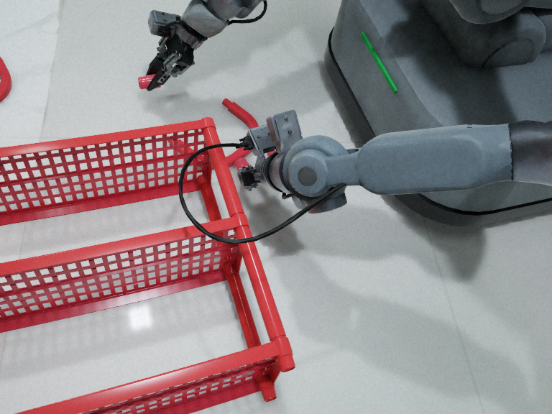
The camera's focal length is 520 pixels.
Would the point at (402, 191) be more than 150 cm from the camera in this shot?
no

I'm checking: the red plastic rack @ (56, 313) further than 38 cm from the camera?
yes

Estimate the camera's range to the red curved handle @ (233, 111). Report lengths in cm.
110.1

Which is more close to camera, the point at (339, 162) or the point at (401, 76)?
point at (339, 162)

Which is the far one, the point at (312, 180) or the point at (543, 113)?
point at (543, 113)

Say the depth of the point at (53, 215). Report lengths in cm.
91.5

